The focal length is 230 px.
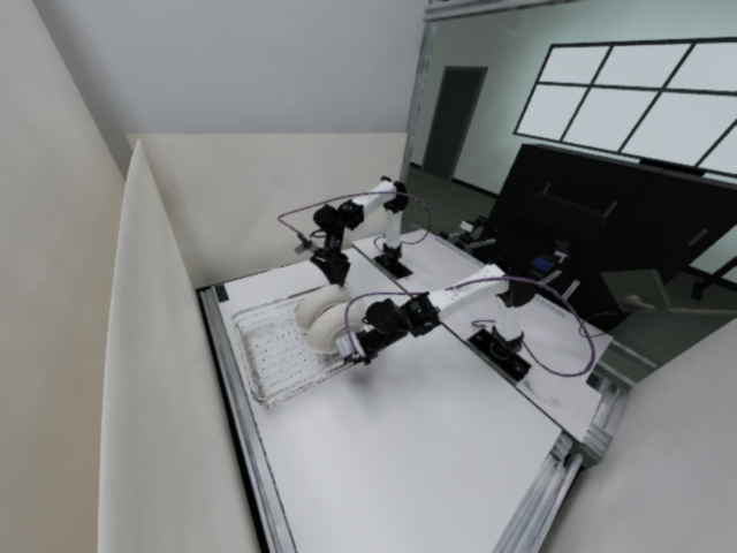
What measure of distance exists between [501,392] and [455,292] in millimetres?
444

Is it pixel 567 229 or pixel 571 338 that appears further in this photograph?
pixel 567 229

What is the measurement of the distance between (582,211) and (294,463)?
6.221ft

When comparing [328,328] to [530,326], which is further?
[530,326]

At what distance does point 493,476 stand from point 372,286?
0.735 metres

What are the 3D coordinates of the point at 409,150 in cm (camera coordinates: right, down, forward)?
(22.6, -69.8, 128.7)

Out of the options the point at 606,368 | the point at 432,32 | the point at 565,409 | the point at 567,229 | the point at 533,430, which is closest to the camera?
the point at 533,430

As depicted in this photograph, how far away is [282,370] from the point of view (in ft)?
2.252

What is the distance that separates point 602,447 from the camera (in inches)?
25.39

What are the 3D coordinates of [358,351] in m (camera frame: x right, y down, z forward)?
(-0.021, 0.164, 0.505)

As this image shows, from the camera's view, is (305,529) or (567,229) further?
(567,229)

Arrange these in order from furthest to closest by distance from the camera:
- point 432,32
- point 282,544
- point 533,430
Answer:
point 432,32 > point 533,430 > point 282,544

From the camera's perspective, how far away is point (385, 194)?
2.731ft

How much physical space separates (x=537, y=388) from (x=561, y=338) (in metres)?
0.323

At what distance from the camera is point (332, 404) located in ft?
2.147

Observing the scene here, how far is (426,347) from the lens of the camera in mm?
845

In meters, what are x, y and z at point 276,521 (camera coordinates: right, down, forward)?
(-0.190, 0.509, 0.484)

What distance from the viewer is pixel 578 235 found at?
1454 mm

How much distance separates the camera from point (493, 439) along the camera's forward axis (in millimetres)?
632

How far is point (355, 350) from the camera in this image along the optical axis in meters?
0.490

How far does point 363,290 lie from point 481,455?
2.219 feet

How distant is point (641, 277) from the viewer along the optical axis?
697mm

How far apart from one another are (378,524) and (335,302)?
0.514 meters
